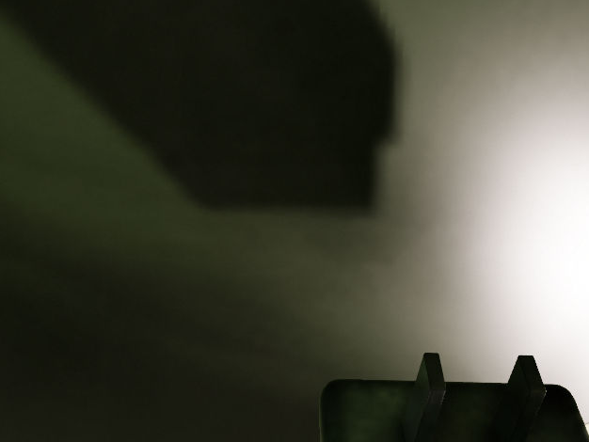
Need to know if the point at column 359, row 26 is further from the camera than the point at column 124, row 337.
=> No.
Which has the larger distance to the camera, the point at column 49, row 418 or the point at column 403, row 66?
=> The point at column 49, row 418.
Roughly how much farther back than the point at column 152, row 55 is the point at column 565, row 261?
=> ~2.2 cm.
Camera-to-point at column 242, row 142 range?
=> ~12.5 cm.
